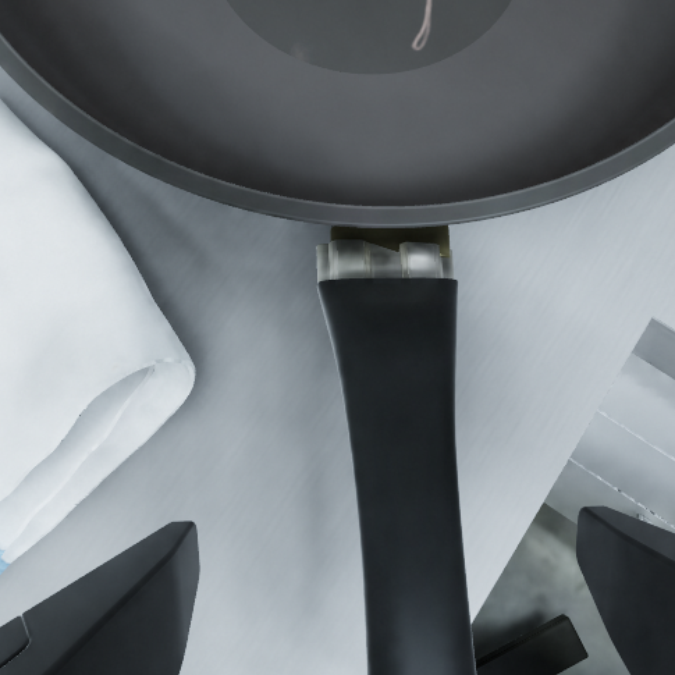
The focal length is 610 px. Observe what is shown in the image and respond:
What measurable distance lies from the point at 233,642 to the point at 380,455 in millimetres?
107

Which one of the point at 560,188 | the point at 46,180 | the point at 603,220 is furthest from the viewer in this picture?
the point at 603,220

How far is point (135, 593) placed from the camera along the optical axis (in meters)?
0.076

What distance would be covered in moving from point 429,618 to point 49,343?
0.478 feet

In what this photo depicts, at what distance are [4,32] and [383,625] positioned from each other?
0.205 metres

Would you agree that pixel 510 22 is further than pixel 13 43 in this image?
Yes

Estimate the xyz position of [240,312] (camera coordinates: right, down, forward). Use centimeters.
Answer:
(-3.7, -1.0, 23.3)

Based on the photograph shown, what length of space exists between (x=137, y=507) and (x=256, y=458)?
45mm

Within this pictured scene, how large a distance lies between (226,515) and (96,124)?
13.5cm

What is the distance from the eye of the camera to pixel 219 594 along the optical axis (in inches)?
8.38

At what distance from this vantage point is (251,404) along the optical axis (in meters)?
0.226

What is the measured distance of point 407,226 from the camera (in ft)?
0.585

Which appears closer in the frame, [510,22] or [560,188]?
[560,188]

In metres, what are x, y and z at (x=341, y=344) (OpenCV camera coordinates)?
(0.001, 0.002, 0.164)

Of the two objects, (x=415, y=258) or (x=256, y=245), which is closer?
(x=415, y=258)

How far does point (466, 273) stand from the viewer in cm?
23.7

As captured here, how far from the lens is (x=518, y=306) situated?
0.770 ft

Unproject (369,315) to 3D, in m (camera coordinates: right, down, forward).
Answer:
(0.009, -0.006, 0.167)

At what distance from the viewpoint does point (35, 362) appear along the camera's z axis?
20.3cm

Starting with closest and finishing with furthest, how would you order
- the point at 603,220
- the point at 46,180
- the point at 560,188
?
the point at 560,188 < the point at 46,180 < the point at 603,220

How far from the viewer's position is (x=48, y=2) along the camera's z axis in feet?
0.786

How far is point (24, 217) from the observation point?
21.5 centimetres

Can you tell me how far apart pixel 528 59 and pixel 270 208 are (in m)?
0.144
